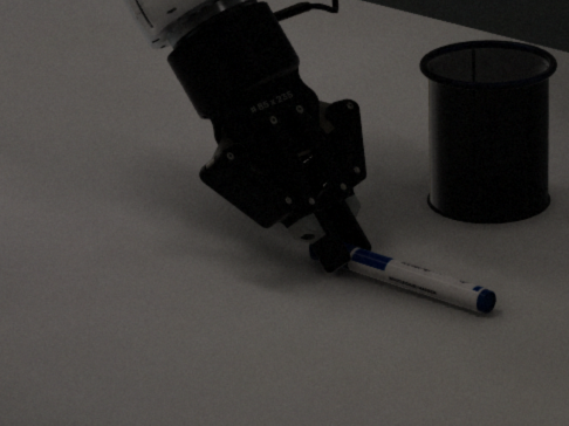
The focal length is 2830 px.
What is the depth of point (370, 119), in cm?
207.7
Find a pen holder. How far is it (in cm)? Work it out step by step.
Pixel: (504, 105)
Edge pixels: (488, 39), (488, 223)
Apparent size = 223 - 39 = 184 px
Real size ≈ 13.1 cm
Depth = focal length * real size / apparent size = 2830 * 13.1 / 184 = 201.5 cm
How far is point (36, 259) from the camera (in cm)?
184.9
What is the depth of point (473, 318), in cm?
174.1
